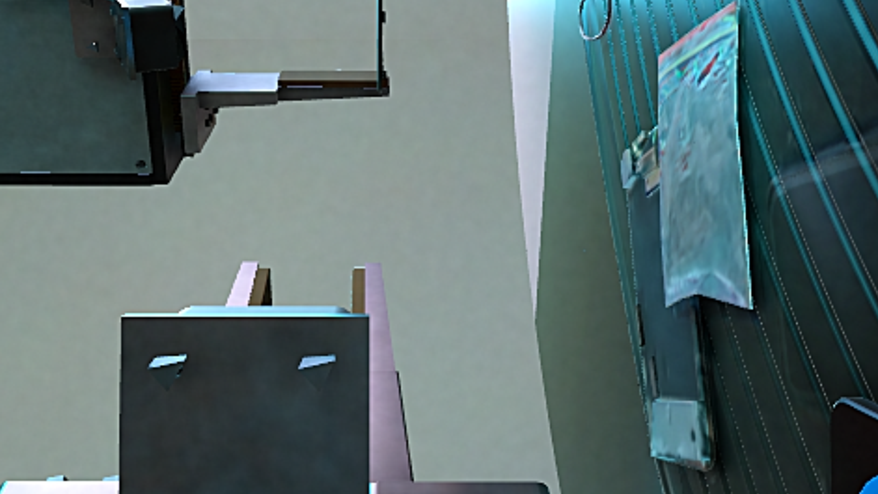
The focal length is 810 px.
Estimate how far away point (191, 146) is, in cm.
34.1
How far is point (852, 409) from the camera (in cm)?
20.8
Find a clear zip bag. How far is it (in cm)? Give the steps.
Position in the image: (699, 150)
Edges: (696, 26), (707, 296)
Apparent size = sqrt((707 - 696)^2 + (296 - 26)^2) = 270 px
Real size ≈ 10.5 cm
Depth = focal length * real size / apparent size = 810 * 10.5 / 270 = 31.5 cm
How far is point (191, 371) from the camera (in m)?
0.09
